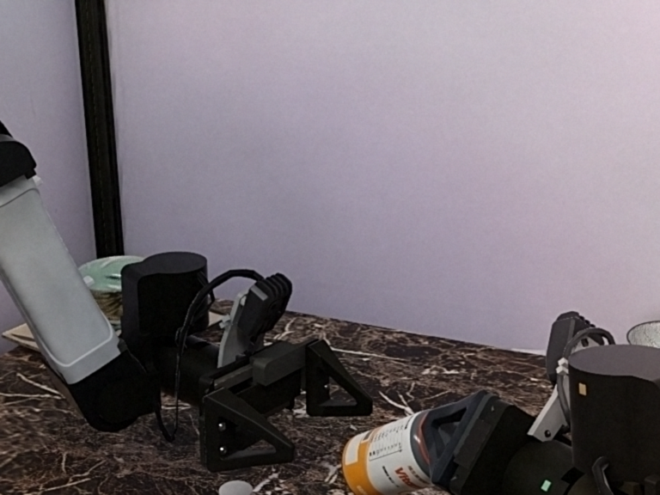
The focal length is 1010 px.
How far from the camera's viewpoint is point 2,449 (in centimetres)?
102.0

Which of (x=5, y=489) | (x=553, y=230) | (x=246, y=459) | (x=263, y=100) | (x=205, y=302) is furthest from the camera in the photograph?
(x=263, y=100)

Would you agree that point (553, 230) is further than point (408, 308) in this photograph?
No

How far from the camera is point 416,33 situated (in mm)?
1210

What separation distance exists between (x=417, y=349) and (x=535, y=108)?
32.4 centimetres

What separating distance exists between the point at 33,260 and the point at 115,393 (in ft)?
0.44

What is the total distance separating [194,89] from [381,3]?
0.30 m

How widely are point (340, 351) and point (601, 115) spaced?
41.6 cm

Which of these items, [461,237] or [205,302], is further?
[461,237]

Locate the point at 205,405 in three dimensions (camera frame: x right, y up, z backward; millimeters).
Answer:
(-96, -122, -776)

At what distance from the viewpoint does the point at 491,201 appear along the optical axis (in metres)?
1.24

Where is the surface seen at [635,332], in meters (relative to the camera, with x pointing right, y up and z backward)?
(0.352, -0.098, -1.159)

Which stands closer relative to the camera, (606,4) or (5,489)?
(5,489)

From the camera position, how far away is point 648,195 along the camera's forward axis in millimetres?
1155

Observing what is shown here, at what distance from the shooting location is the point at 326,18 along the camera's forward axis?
49.30 inches

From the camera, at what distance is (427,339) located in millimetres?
1269

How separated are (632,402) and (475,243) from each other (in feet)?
2.47

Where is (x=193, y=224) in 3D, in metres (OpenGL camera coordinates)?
(-0.194, 0.032, -1.433)

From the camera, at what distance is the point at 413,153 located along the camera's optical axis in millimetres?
1259

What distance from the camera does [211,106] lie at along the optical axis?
1360mm

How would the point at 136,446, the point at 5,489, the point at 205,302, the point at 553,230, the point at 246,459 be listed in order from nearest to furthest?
1. the point at 246,459
2. the point at 205,302
3. the point at 5,489
4. the point at 136,446
5. the point at 553,230

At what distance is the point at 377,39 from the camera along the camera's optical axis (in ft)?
4.04

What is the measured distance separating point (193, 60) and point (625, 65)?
0.56 meters
